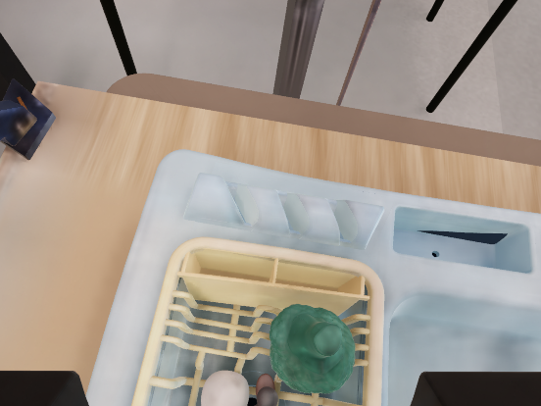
### How far is the green toy broccoli at pixel (303, 333) away from the blue clamp at pixel (5, 122)? Measure in cm. Just the number.
28.5

### What's the depth of the green toy broccoli at pixel (303, 333) in this frame? Measure in cm. Just the number.
20.4

### Farther one, the yellow dish rack at pixel (257, 268) or the blue clamp at pixel (5, 122)?
blue clamp

### The spot at pixel (468, 322) and the spot at pixel (94, 371): which one is nearer to the camera?
spot at pixel (94, 371)

### How far from the camera would you say the spot at pixel (413, 261) is? Measure in cm. Just the number.
25.3

### Depth-wise, which is further back, the spot at pixel (232, 293) or the spot at pixel (20, 87)?
spot at pixel (20, 87)

### From where this photo was taken, how far away is the spot at pixel (267, 201)? Measure in cm. Just the number.
23.8

### Say how far the yellow dish rack at pixel (257, 268) is from the spot at pixel (232, 293). Measure in cm. Just the number.
2.4

